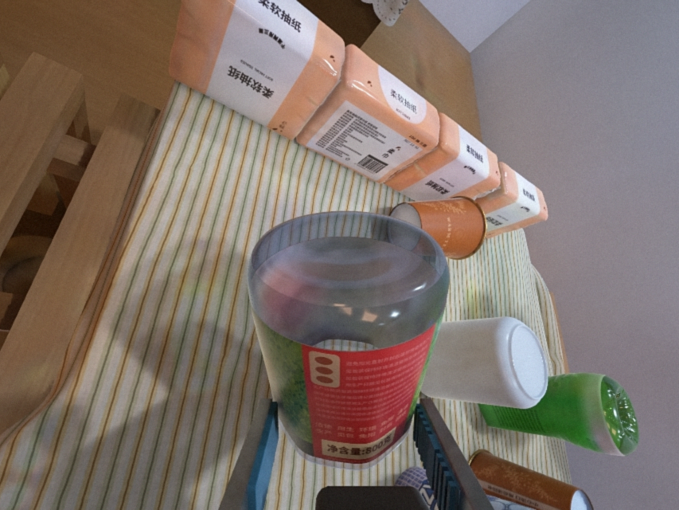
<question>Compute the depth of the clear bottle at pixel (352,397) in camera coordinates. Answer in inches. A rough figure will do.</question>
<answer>4 in.</answer>
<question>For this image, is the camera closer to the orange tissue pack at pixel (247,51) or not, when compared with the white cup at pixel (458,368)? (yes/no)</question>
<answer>Yes.</answer>
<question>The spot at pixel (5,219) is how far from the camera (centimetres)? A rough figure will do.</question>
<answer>17 cm.</answer>
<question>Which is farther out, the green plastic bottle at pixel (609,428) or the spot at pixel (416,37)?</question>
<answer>The spot at pixel (416,37).</answer>
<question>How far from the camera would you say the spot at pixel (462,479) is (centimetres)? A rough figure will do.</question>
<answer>11 cm.</answer>
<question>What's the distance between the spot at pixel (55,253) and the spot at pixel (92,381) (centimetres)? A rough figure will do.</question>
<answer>9 cm.</answer>
